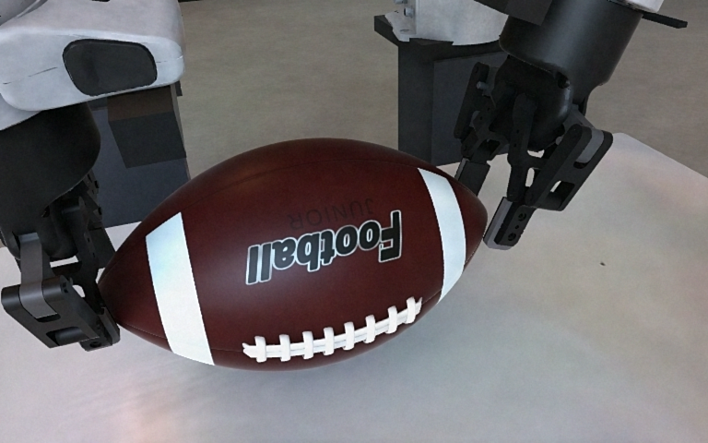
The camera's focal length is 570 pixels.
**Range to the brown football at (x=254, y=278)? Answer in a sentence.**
The distance between the camera and the brown football at (x=254, y=278) comes out to 12.0 inches.

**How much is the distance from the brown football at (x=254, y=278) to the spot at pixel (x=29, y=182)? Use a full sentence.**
The distance separating the brown football at (x=254, y=278) and the spot at pixel (x=29, y=182) is roughly 4.5 inches.

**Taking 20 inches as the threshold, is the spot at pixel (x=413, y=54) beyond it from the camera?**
yes

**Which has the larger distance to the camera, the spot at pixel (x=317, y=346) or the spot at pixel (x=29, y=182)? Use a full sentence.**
For the spot at pixel (x=317, y=346) versus the spot at pixel (x=29, y=182), the deeper object is the spot at pixel (x=317, y=346).

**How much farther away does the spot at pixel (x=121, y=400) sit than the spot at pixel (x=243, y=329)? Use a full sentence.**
The depth gap between the spot at pixel (x=243, y=329) and the farther spot at pixel (x=121, y=400) is 2.5 inches.

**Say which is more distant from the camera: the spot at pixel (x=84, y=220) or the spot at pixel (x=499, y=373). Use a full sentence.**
For the spot at pixel (x=84, y=220) versus the spot at pixel (x=499, y=373), the deeper object is the spot at pixel (x=499, y=373).

